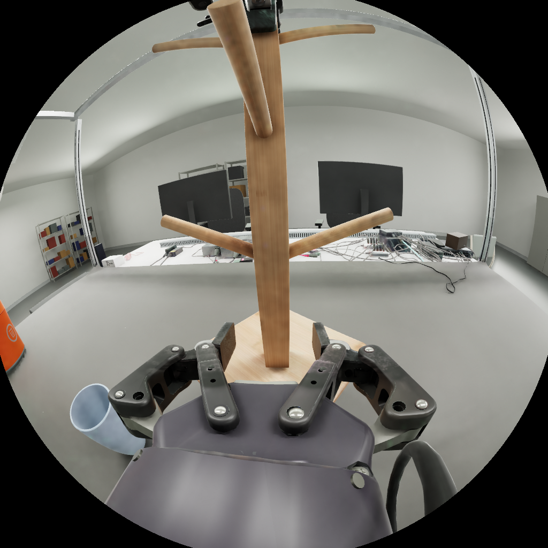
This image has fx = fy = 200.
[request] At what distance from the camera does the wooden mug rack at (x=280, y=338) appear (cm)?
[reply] It's roughly 16.7 centimetres from the lens.
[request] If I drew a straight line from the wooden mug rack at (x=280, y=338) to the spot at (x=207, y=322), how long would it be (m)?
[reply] It comes to 0.345 metres.
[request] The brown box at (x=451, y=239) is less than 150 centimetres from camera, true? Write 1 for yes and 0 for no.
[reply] 1
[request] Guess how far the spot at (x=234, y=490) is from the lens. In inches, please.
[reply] The camera is 0.7 inches from the spot at (x=234, y=490).
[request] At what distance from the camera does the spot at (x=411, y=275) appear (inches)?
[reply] Its depth is about 23.4 inches.
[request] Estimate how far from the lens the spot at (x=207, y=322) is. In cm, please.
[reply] The depth is 45.9 centimetres.
